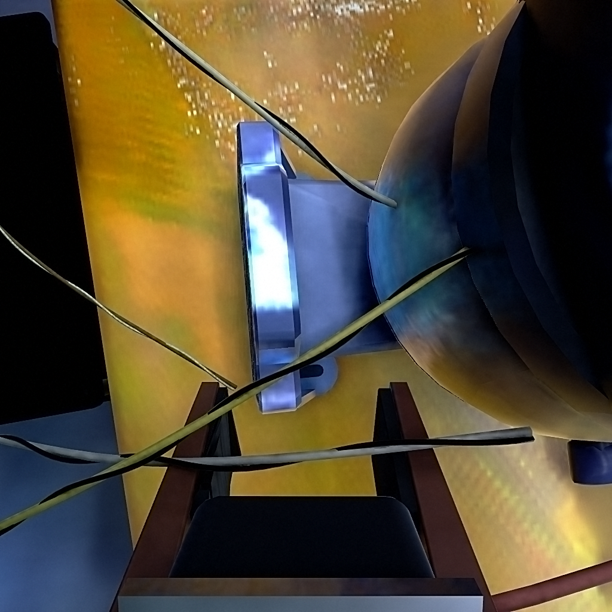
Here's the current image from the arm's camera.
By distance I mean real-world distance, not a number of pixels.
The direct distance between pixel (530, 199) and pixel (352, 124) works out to 151 mm.
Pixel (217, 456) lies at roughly 104 mm from the camera.
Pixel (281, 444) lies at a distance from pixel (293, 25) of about 184 mm.
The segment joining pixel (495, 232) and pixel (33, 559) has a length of 1078 mm.
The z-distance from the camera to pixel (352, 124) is 216 mm.
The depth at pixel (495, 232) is 82 mm.
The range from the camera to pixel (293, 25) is 219 mm.
